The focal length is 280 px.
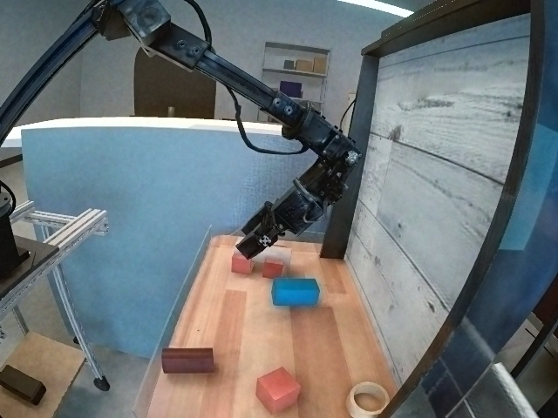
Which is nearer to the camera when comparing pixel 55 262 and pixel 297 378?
pixel 297 378

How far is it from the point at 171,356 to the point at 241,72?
0.279m

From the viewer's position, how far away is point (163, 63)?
48.47 inches

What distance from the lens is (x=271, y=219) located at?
14.66 inches

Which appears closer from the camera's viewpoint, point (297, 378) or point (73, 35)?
point (73, 35)

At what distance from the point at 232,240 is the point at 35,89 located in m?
0.413

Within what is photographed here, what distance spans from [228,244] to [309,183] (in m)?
0.243

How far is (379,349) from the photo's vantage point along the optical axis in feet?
0.984

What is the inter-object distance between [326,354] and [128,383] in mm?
745

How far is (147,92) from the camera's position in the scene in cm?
130.4

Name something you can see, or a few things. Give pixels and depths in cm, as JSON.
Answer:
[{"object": "tan ring", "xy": [380, 395], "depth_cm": 22.8}, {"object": "blue block", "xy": [301, 293], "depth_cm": 36.2}, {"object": "red cube", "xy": [285, 392], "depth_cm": 20.9}, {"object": "dark red cylinder", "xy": [199, 364], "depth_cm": 23.5}, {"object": "red arch block", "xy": [275, 269], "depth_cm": 41.7}]

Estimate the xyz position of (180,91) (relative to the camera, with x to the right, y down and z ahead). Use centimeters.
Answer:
(-50.8, -60.2, 131.3)

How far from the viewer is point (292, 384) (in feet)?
0.714

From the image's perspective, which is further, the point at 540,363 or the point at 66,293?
the point at 540,363

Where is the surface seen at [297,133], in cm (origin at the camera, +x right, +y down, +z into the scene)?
(1.9, -7.7, 28.1)

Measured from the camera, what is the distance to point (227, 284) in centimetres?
39.9

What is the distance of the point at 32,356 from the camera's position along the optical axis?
48.8 cm

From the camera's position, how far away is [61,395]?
0.426 meters
